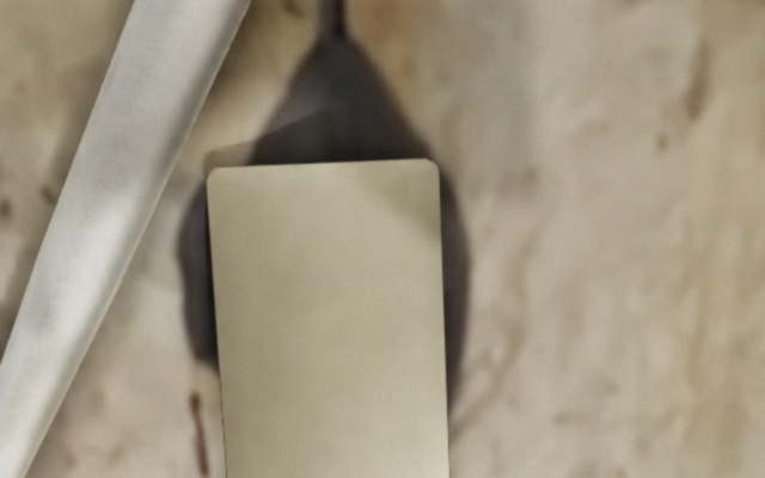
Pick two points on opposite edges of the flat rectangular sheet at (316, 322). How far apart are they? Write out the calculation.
True size ≈ 4.0 cm
Opposite edges: (216, 326), (444, 317)
Size in the image = √((444 − 216)² + (326 − 317)²) = 228 px
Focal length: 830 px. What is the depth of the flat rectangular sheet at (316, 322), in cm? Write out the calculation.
Distance from the camera = focal length × true size / size in the image = 830 × 4.0 / 228 = 14.6 cm
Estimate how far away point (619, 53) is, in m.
0.144
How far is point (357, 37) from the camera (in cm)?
14.7
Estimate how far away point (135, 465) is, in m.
0.150
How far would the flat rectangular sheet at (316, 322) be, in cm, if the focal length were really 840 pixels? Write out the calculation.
Distance from the camera = focal length × true size / size in the image = 840 × 4.0 / 228 = 14.7 cm
